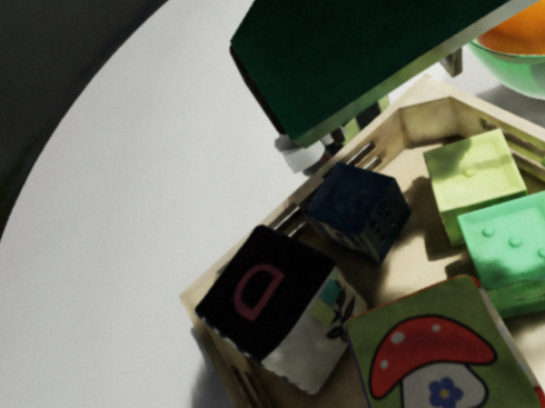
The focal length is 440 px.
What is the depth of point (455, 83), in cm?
42.0
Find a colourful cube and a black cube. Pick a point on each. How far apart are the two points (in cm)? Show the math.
Colourful cube: at (448, 357), depth ≈ 22.2 cm
Black cube: at (274, 291), depth ≈ 29.1 cm
Gap in the image plane ≈ 8.9 cm
Depth gap = 29.1 − 22.2 = 6.9 cm
Straight-line distance = √(gap in the image plane² + depth gap²) = √(8.9² + 6.9²) = 11.3 cm
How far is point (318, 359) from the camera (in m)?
0.302
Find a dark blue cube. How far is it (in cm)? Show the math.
Location: (378, 212)
Edges: (320, 186), (399, 233)
Apparent size = √((399 − 320)² + (233 − 186)²) = 92 px
Real size ≈ 7.5 cm
Distance from the camera = focal length × real size ÷ apparent size = 440 × 7.5 ÷ 92 = 35.9 cm
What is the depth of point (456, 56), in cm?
26.5
